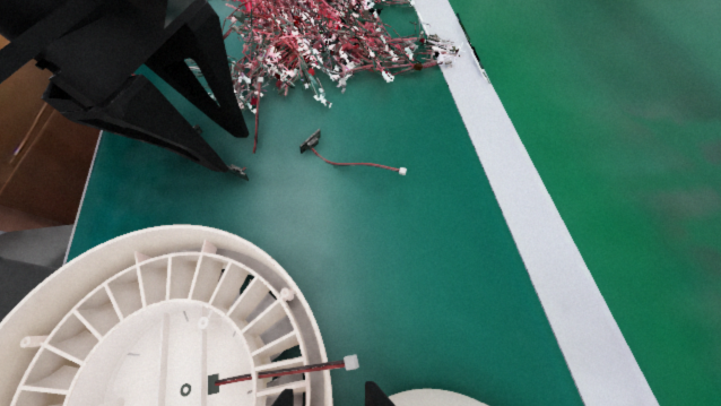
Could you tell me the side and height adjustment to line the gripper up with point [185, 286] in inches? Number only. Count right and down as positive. [-2.9, -0.5]
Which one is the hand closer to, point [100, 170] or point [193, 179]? point [193, 179]
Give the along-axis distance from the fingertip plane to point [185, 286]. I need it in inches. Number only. 2.3
